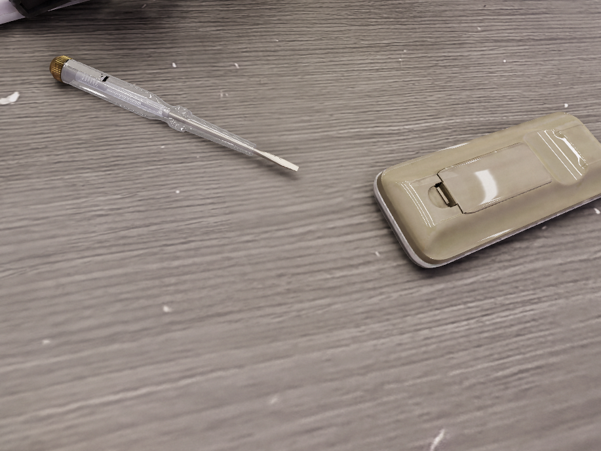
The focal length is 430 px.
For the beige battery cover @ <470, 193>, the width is 1.0 inches.
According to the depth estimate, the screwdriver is 8.3 inches from the camera.
